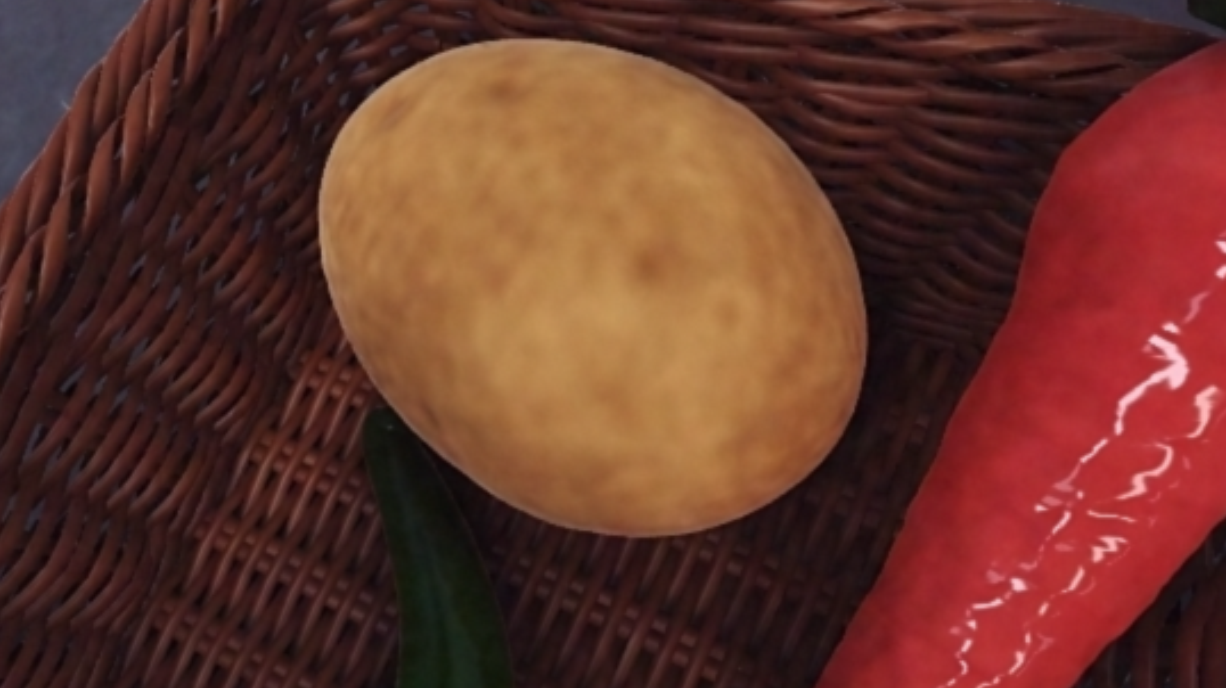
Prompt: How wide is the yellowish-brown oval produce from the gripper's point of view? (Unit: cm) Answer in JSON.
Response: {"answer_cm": 8.1}

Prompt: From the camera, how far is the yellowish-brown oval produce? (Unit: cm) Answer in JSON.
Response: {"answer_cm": 10.5}

